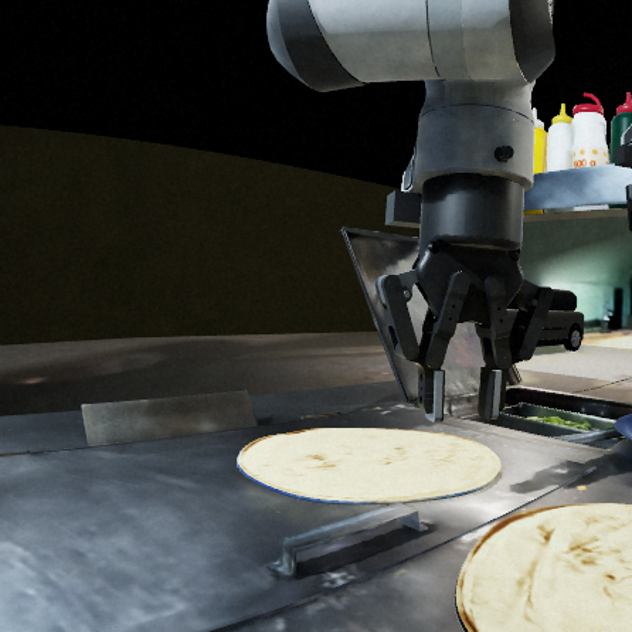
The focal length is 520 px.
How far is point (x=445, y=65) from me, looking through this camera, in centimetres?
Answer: The depth of point (x=445, y=65) is 27.9cm.
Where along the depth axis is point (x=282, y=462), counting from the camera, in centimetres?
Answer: The scene depth at point (x=282, y=462) is 48.8cm.
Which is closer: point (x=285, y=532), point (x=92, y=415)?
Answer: Measured from the camera, the closer of point (x=285, y=532) and point (x=92, y=415) is point (x=285, y=532).
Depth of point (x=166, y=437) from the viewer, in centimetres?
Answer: From the lens, point (x=166, y=437) is about 58.6cm away.
